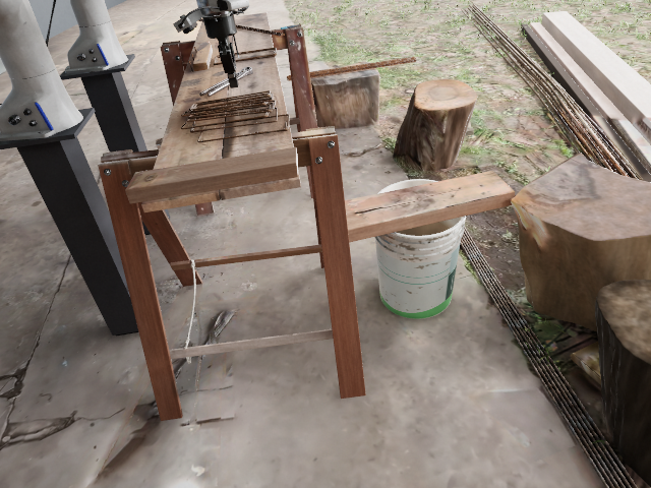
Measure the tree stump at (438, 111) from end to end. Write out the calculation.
Actual span ~ 47.2 cm
Opposite edges: (419, 170), (450, 79)
Span in pixels = sqrt((450 - 419)**2 + (170 - 79)**2) = 96 px
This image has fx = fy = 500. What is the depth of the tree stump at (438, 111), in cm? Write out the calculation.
Depth = focal length * actual span / span in pixels = 500 * 47.2 / 96 = 245.8 cm
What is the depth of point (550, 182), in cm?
151.6
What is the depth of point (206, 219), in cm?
228.9
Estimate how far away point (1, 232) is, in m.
2.361
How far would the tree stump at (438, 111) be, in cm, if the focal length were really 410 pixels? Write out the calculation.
Depth = focal length * actual span / span in pixels = 410 * 47.2 / 96 = 201.6 cm
